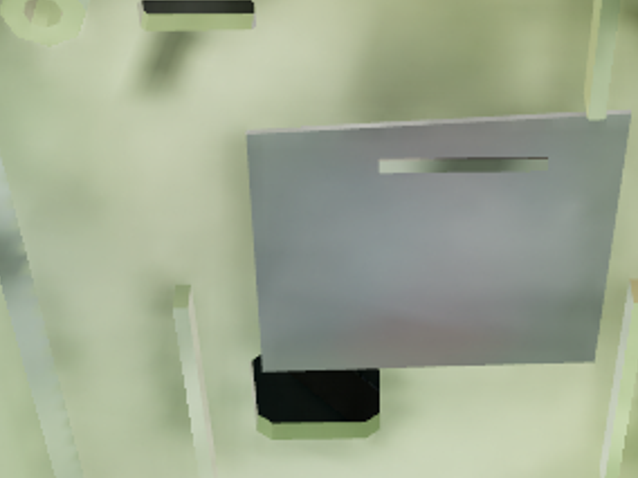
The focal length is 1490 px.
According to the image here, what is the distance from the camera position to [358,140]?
0.09m

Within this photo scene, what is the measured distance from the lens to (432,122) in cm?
8.6

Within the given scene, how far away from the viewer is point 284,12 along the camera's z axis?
82 mm

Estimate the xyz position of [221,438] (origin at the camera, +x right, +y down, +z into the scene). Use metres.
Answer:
(-0.007, 0.015, 0.110)

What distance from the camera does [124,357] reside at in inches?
4.09

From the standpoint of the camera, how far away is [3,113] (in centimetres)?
8.8

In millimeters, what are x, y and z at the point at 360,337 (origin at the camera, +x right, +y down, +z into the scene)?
(3, 7, 99)

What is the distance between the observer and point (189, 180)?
0.301ft

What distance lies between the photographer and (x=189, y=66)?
0.280ft

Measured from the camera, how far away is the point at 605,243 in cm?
9.2

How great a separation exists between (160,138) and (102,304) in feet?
0.05

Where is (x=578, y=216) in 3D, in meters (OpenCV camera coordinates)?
(0.016, -0.001, 0.091)

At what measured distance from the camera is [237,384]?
0.347 ft
